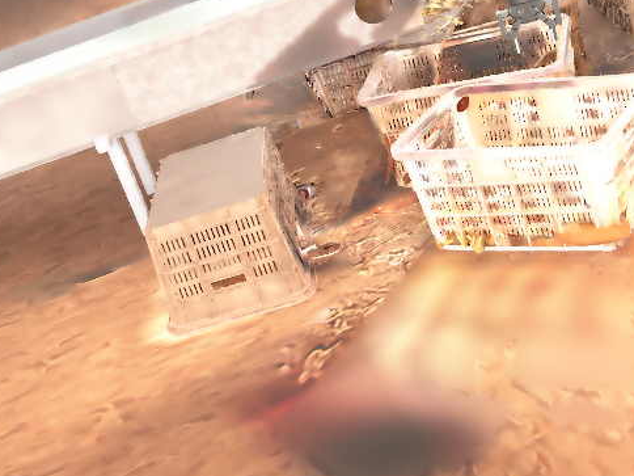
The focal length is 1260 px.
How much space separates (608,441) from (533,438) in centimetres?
13.7

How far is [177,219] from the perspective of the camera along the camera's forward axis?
9.620ft

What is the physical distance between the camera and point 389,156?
10.862ft

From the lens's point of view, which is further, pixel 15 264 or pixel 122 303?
pixel 15 264

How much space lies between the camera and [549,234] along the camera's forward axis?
2791 mm

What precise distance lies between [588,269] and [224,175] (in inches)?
36.31

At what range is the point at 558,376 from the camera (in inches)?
94.27

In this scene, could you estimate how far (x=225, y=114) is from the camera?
4323mm

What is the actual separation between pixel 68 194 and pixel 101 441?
1.561 meters

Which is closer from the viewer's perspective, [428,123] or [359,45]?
[428,123]

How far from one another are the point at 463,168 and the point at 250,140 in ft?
2.174

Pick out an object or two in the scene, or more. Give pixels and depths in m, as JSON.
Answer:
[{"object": "long metal structure", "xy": [189, 78], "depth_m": 3.340}, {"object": "white crate", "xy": [608, 165], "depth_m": 2.640}]

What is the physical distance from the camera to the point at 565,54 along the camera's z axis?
3113 millimetres

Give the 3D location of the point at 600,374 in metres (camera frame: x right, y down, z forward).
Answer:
(0.531, 0.255, 2.360)

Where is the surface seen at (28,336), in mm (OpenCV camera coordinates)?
(-752, 256, 3279)

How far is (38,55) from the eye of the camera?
12.488 ft

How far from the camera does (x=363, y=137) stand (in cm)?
375.6

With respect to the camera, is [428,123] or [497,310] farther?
[428,123]
